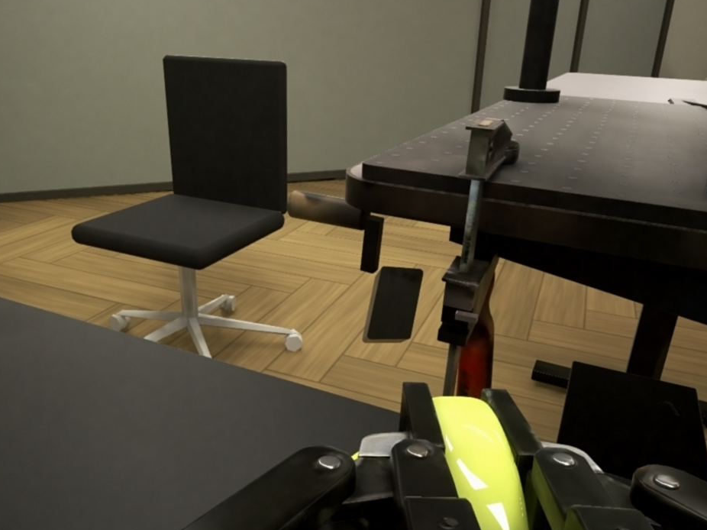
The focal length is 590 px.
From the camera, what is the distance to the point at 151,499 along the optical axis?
29.0 cm

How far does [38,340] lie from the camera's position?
432 mm

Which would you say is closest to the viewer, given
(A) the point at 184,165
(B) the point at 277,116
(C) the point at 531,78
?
(C) the point at 531,78

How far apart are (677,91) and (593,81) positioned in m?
0.20

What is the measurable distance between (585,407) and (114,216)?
4.476ft

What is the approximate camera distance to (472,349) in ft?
1.48

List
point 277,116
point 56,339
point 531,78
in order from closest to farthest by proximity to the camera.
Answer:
point 56,339, point 531,78, point 277,116

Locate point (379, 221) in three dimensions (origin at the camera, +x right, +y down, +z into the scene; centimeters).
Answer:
(2.0, -3.4, 46.1)

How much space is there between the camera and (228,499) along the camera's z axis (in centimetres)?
10.2

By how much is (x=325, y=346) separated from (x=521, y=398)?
2.129ft

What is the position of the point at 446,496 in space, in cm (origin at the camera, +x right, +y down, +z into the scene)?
(1.7, 4.2, 10.7)

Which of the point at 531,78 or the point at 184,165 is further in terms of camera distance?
the point at 184,165

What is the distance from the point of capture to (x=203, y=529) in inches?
3.71

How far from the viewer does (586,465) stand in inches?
4.78

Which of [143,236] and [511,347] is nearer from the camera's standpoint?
[143,236]

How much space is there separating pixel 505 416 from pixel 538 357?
1.93 m

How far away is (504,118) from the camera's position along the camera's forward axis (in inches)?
24.29

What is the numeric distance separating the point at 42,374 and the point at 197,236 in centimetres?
122.1

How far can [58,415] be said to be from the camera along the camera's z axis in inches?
13.75

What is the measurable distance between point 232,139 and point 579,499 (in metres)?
1.83

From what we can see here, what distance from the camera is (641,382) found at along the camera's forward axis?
1094 millimetres

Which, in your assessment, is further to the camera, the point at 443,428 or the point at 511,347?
the point at 511,347

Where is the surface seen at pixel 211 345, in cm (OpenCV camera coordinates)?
(-47.6, 26.9, 195.6)
